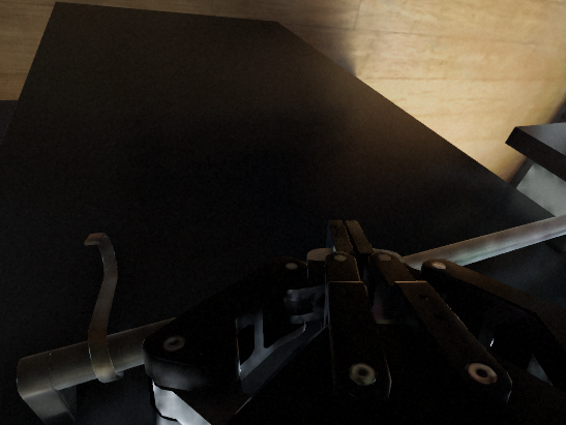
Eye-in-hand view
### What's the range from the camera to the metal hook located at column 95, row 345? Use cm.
11.5 centimetres.

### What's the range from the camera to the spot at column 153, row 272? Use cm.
18.7 centimetres.

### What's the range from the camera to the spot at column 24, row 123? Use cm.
28.9 centimetres.

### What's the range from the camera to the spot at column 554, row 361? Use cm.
8.2 centimetres.

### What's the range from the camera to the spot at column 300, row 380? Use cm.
7.5 centimetres.

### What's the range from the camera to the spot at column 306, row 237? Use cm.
22.4 centimetres.

